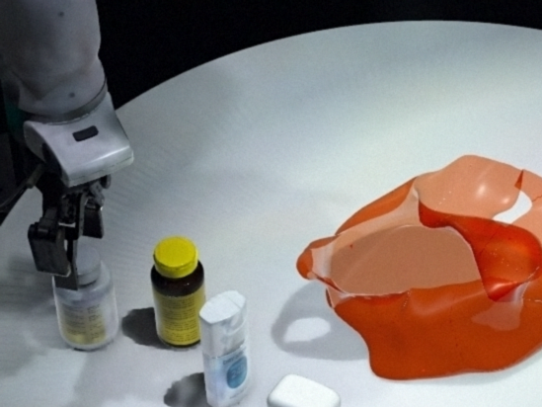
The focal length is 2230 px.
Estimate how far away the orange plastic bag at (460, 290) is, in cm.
219.9
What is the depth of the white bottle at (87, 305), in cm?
208.1
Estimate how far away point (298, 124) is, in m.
2.336
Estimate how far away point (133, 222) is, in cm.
223.4
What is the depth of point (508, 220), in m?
2.232
